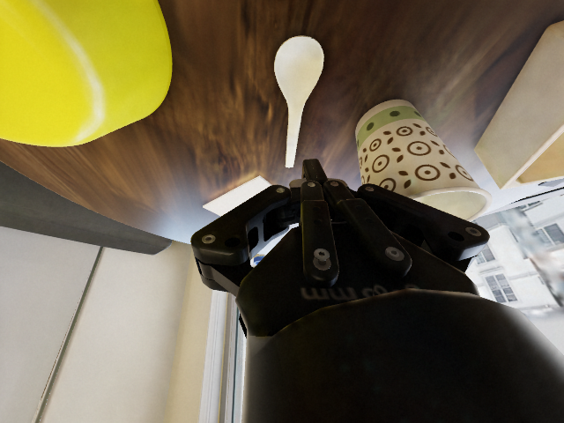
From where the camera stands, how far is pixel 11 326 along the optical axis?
0.944 metres

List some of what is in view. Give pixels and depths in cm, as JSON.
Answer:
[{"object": "white spoon", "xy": [295, 73], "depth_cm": 17.7}]

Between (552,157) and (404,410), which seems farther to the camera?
(552,157)

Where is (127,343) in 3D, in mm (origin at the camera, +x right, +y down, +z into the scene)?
(-875, 745, 1231)

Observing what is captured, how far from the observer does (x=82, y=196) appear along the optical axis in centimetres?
31.8

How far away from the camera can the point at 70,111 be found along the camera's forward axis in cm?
13.0

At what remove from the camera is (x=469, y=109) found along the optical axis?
0.218 m

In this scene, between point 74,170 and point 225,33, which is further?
point 74,170

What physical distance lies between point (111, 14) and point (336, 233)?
165 millimetres

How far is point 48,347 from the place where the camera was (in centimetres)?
100.2

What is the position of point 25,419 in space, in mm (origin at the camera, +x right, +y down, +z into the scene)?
(-1049, 847, 889)

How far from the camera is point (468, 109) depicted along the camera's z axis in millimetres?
218

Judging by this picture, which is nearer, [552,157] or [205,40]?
[205,40]

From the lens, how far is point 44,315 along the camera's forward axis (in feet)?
3.364

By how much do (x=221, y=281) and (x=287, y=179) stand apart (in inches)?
9.09

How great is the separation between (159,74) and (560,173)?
15.13 inches

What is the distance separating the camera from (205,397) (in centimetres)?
113.2

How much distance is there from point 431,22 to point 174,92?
20.4cm
